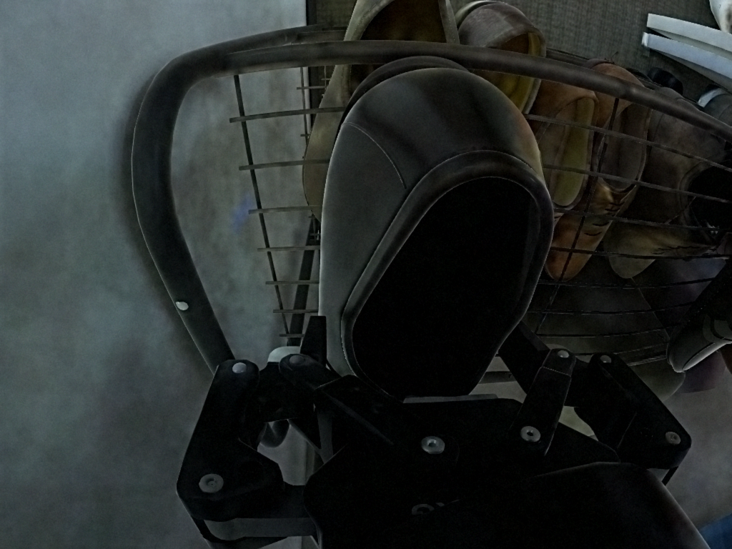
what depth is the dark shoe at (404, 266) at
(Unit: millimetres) About 184 mm
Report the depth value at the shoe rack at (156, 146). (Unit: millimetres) About 94 mm
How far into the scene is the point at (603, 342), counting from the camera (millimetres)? About 432 mm
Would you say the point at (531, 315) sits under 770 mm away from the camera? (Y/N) Y
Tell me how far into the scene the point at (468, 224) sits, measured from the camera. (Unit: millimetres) About 162 mm
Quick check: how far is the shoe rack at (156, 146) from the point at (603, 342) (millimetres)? About 564 mm
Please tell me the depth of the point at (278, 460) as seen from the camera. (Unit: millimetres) About 323 mm
